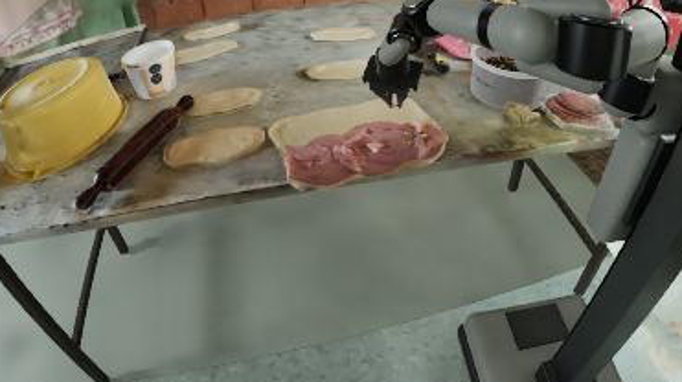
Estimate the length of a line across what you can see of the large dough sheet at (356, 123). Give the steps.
True size ≈ 32.5 cm
Edges: (270, 138), (422, 112)
Size in pixels = √((422 - 270)² + (138 - 112)²) = 154 px
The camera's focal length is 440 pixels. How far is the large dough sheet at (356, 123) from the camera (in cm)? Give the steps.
Distance = focal length × true size / size in pixels = 440 × 32.5 / 154 = 92.9 cm
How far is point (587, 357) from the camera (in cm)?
98.5
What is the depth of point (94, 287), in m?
1.716
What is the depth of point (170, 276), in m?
1.778
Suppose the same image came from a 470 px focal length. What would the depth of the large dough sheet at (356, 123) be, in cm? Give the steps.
Distance = focal length × true size / size in pixels = 470 × 32.5 / 154 = 99.2 cm
